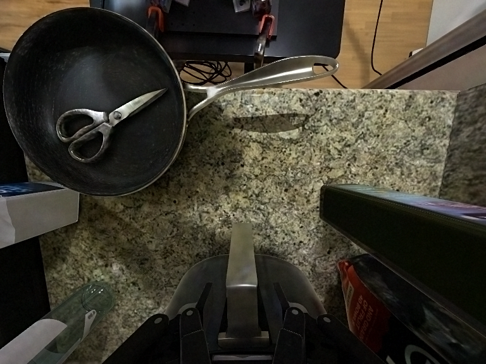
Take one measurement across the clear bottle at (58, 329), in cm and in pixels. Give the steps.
Actual size ≈ 7.3 cm
Opposite edges: (46, 314), (74, 350)
Size in pixels = √((74 − 46)² + (350 − 314)²) = 46 px
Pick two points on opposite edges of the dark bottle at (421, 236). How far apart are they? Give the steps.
Actual size ≈ 8.8 cm
Opposite edges: (395, 273), (448, 200)
Size in pixels = √((448 − 395)² + (273 − 200)²) = 90 px
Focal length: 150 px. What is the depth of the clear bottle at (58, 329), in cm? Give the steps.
Depth = focal length × actual size / size in pixels = 150 × 7.3 / 46 = 23.8 cm
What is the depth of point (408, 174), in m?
0.279
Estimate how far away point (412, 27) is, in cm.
106.7
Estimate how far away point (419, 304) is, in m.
0.217
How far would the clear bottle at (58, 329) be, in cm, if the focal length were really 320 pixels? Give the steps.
Depth = focal length × actual size / size in pixels = 320 × 7.3 / 46 = 50.8 cm
